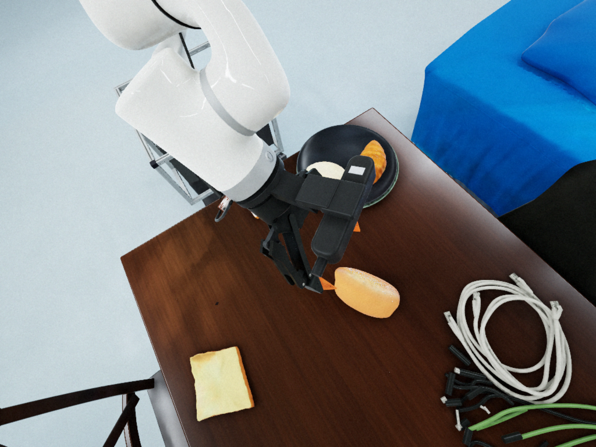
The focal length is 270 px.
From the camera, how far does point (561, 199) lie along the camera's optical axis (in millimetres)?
584

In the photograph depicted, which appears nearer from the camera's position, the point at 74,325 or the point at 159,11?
the point at 159,11

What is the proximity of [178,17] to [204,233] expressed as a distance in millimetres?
485

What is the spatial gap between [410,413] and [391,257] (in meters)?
0.295

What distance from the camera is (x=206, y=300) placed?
0.612m

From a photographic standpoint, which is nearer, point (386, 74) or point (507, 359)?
point (507, 359)

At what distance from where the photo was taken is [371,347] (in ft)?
1.778

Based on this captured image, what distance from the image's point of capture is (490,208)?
55.91 inches

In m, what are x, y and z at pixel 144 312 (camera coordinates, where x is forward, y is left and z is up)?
(0.615, 0.350, -0.204)

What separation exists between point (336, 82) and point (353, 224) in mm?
1889

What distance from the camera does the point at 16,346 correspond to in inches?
54.13

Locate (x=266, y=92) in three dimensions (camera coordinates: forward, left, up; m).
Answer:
(0.239, 0.028, 0.117)

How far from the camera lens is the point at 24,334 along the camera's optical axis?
4.575ft

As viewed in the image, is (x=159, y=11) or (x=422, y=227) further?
(x=422, y=227)

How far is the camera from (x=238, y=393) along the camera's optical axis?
52.0 centimetres

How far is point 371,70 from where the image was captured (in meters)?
1.911

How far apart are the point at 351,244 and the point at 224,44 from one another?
488 millimetres

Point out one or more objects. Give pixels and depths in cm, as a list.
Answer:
- dining chair (128, 412): 74.2 cm
- coiled white cable (526, 294): 54.5 cm
- orange bread roll (365, 297): 52.4 cm
- yellow bread slice (231, 387): 52.5 cm
